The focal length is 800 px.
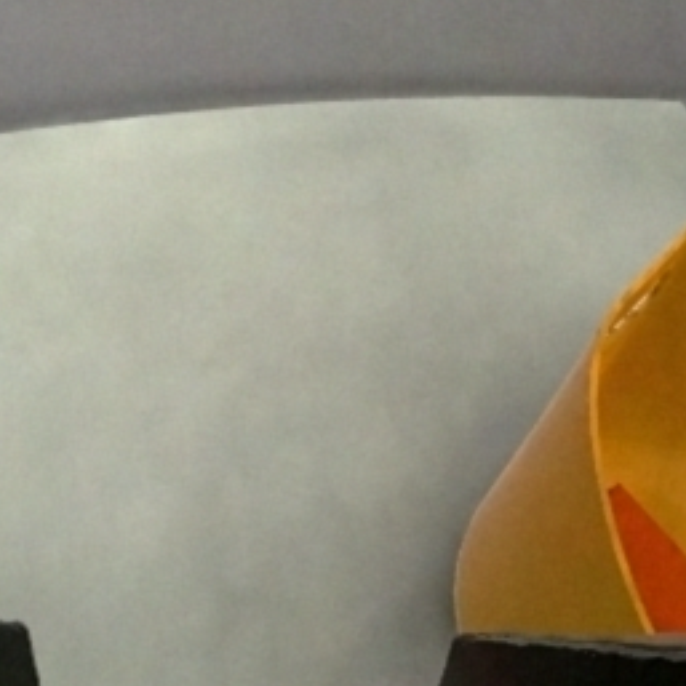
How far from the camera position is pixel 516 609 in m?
0.217

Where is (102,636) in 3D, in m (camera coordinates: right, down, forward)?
(-0.076, 0.095, 0.239)

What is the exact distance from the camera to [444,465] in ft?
1.064

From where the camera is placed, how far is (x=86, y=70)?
13.92 inches

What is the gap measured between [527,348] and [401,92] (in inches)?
7.34

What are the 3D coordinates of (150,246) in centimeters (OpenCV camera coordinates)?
(-8.3, -4.2, 34.3)

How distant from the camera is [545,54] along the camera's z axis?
1.647 ft

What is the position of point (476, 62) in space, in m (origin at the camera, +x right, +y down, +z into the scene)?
(0.086, -0.175, 0.480)

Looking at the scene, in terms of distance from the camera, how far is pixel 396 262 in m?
0.386

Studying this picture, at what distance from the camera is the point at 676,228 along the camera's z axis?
49.6cm

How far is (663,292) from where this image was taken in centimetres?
29.1

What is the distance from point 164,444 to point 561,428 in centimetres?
15.0

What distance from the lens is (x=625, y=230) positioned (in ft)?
1.548

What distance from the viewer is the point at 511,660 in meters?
0.068
